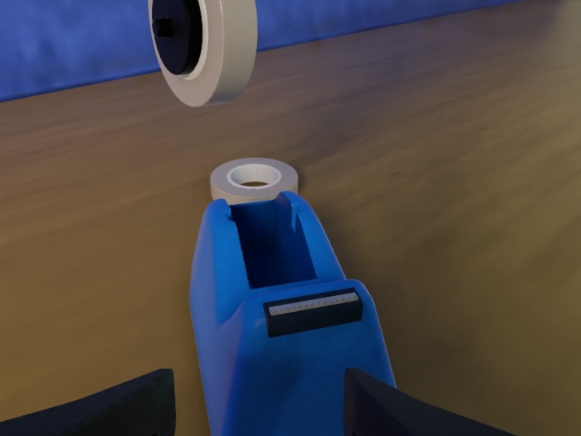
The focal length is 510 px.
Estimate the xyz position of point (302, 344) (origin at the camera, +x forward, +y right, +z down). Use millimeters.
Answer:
(139, 3, 34)

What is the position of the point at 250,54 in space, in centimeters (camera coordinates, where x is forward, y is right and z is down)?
(12.9, -1.0, -4.1)

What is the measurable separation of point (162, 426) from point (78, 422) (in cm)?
3.9

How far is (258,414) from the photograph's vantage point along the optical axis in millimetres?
142

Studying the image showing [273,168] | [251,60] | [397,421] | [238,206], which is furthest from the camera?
[273,168]

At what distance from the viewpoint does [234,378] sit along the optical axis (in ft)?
0.46

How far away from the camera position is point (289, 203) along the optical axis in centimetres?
19.5

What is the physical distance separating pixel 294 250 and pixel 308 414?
0.07 m

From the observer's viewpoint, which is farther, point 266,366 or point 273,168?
point 273,168

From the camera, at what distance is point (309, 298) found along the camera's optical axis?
13.8cm

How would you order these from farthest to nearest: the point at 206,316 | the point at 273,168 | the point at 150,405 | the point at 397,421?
the point at 273,168 → the point at 206,316 → the point at 150,405 → the point at 397,421

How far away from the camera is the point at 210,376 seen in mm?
163

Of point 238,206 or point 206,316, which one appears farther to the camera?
point 238,206

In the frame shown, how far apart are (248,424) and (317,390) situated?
0.02 metres

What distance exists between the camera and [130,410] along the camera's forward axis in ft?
0.27

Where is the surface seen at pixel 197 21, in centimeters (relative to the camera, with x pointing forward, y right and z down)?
(12.8, -2.3, -4.9)

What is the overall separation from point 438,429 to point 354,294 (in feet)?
0.25

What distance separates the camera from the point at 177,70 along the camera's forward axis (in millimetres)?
138

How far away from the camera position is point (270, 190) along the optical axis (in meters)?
0.27

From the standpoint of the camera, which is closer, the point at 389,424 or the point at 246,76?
the point at 389,424

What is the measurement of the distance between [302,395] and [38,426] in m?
0.09

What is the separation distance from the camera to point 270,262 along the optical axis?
0.22m

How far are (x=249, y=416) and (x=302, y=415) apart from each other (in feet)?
0.05
